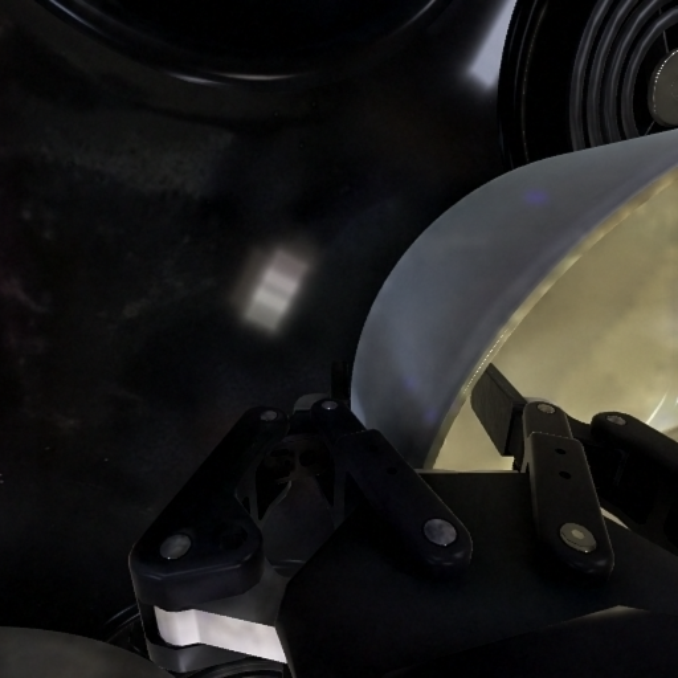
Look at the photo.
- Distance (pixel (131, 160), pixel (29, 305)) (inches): 2.9
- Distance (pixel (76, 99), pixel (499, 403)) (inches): 7.7
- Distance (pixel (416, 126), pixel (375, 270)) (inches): 2.7
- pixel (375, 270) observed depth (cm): 20.0
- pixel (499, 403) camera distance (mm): 142
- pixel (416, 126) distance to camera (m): 0.185
